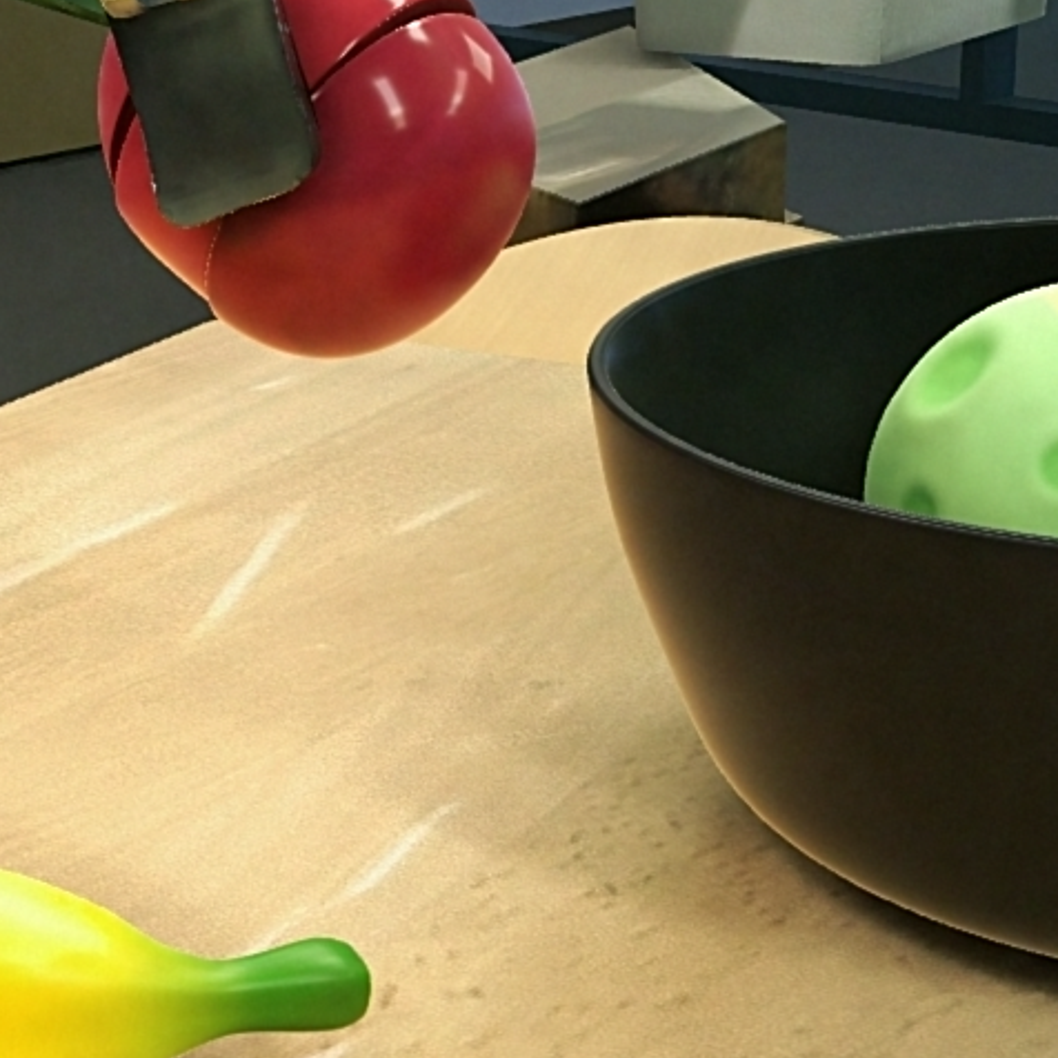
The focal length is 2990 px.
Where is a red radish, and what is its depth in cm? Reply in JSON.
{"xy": [465, 116], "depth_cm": 37.4}
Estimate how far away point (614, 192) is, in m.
1.246
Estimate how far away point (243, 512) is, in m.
0.562
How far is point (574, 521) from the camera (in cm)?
54.8
